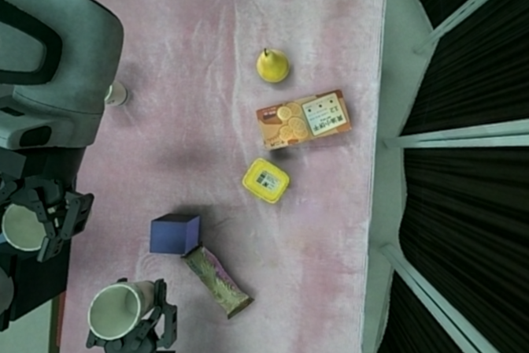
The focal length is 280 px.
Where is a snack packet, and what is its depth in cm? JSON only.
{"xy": [202, 262], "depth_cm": 62.9}
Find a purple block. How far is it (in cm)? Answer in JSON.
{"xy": [179, 242], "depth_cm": 60.2}
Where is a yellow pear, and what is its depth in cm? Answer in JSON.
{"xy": [271, 71], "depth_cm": 62.7}
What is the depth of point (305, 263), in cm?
68.0
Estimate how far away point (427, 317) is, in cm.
86.8
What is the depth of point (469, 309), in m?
0.702
